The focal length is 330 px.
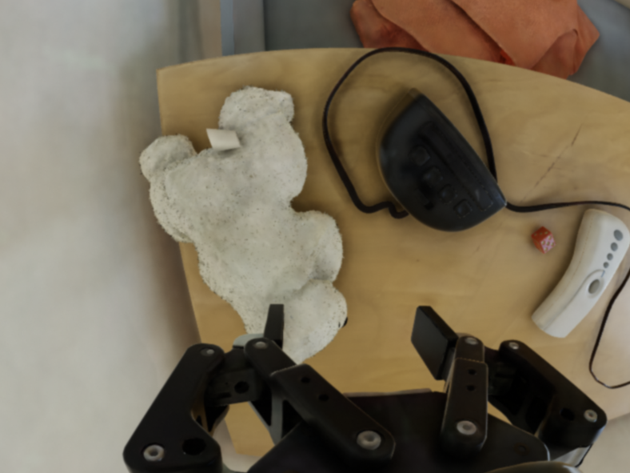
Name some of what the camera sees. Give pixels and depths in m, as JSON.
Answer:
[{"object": "white plush toy", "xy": [243, 158], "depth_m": 0.177}, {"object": "white remote", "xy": [584, 282], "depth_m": 0.222}, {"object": "black cord", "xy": [341, 174], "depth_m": 0.233}]

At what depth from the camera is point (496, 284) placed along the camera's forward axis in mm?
264

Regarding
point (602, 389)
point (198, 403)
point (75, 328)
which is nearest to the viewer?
point (198, 403)

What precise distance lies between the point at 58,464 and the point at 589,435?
31.3cm

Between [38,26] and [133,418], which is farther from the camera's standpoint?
[133,418]

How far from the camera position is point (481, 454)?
0.063m

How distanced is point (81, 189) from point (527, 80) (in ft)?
1.179

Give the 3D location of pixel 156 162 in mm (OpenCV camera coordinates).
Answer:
(-107, -52, 202)

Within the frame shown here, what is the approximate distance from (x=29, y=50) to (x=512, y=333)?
0.476 meters

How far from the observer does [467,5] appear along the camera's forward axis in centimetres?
26.1

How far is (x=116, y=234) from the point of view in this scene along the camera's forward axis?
0.877 ft

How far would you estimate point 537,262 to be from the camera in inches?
9.98

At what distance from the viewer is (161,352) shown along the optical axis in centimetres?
34.5

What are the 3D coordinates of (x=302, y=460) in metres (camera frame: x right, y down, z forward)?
(-0.002, 0.052, 0.064)

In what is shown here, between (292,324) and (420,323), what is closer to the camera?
(420,323)

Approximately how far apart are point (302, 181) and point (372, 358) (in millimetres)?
193

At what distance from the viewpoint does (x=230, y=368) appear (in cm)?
10.3

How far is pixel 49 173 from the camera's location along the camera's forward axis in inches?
6.98
